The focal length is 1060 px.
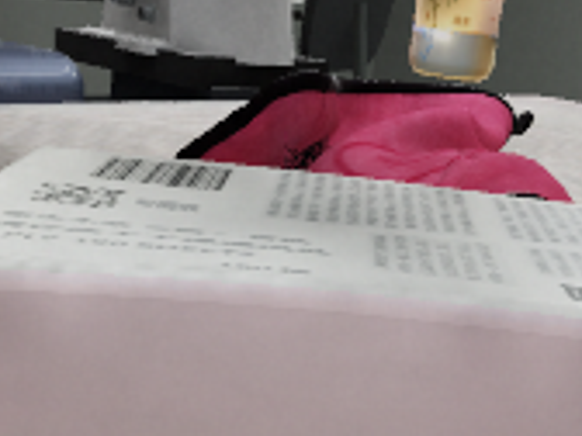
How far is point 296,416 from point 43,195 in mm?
70

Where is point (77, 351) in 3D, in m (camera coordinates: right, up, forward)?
(-0.031, -0.020, 0.160)

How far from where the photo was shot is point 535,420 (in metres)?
0.157

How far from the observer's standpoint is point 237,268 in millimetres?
164

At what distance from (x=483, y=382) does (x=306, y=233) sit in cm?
4.7

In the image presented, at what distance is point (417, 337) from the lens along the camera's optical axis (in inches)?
6.20

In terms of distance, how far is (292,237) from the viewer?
0.612ft

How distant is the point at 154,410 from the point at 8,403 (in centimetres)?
2.1

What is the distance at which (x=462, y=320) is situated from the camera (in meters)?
0.157

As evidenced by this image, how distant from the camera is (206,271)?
0.161 m

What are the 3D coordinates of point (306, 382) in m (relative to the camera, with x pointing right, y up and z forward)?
(0.003, -0.024, 0.158)

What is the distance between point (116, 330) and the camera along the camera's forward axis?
0.160 m

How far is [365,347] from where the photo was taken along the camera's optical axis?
15.8 cm

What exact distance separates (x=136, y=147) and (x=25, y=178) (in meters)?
0.383

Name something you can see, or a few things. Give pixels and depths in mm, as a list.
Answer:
- tissue pack [1, 434]: 162 mm
